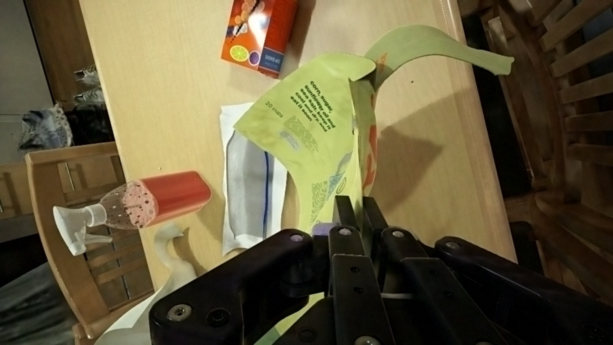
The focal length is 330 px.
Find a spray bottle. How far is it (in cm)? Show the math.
Pixel: (151, 197)
Opposite edges: (106, 213), (207, 184)
Apparent size = sqrt((207 - 106)^2 + (213 - 184)^2) = 105 px
True size: about 18.4 cm
Distance from the camera = focal length * true size / apparent size = 330 * 18.4 / 105 = 57.8 cm
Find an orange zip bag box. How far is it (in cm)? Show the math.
Pixel: (266, 57)
Opposite edges: (228, 23), (288, 39)
Apparent size = sqrt((288 - 228)^2 + (39 - 23)^2) = 62 px
True size: about 9.4 cm
Distance from the camera = focal length * true size / apparent size = 330 * 9.4 / 62 = 50.0 cm
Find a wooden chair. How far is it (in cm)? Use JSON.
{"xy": [65, 263], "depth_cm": 79.9}
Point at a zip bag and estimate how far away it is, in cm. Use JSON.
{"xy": [254, 165], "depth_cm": 59.2}
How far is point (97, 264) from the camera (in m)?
0.84
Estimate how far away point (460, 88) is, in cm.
42.7
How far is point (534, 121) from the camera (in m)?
1.02
